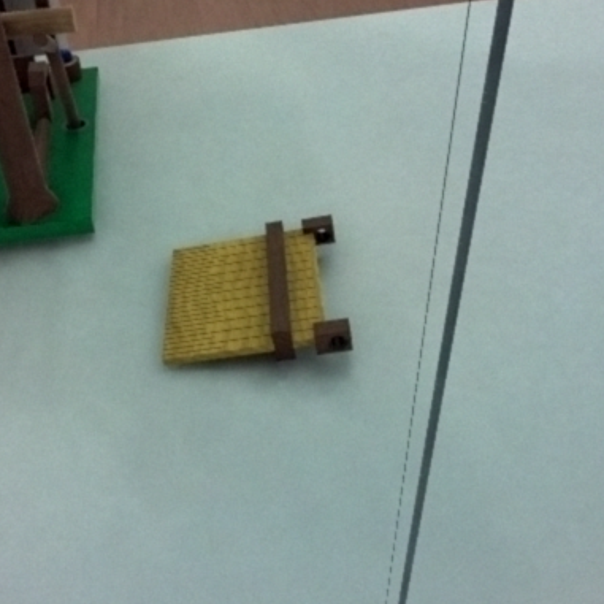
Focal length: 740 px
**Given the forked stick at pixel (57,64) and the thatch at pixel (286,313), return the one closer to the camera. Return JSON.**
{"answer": "thatch"}

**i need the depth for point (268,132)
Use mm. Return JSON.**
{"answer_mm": 565}

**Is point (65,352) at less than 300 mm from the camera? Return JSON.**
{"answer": false}

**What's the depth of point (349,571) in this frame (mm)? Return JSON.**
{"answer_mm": 296}

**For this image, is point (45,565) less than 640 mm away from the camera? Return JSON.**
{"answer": true}

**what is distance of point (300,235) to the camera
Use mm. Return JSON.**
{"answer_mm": 439}

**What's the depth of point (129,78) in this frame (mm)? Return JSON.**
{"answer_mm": 640}

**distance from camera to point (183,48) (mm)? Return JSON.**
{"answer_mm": 685}

